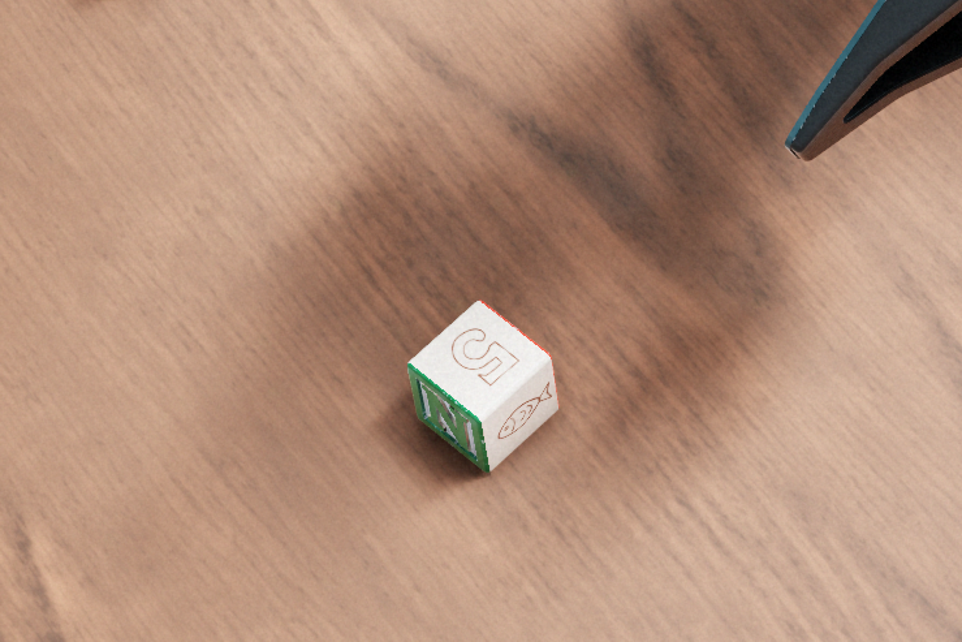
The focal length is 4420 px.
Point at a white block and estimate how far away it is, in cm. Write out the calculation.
Position in the image: (481, 361)
Opposite edges: (438, 336), (529, 435)
Span in pixels = sqrt((529 - 438)**2 + (435 - 336)**2) = 134 px
Real span ~ 4.1 cm
Distance from the camera = focal length * real span / span in pixels = 4420 * 4.1 / 134 = 135.2 cm
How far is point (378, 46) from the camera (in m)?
1.39
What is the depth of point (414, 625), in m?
1.26
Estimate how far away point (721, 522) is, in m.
1.28
